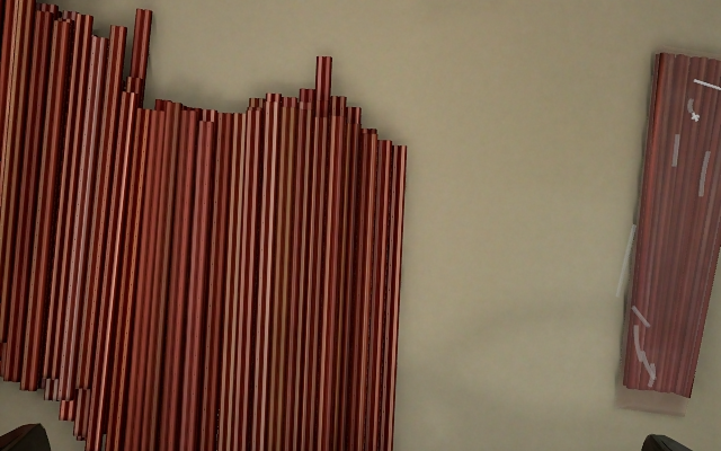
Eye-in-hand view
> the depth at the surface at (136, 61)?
Maybe 21 centimetres.
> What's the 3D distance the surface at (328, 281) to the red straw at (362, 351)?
My estimate is 3 centimetres.
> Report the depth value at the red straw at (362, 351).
21 centimetres from the camera.
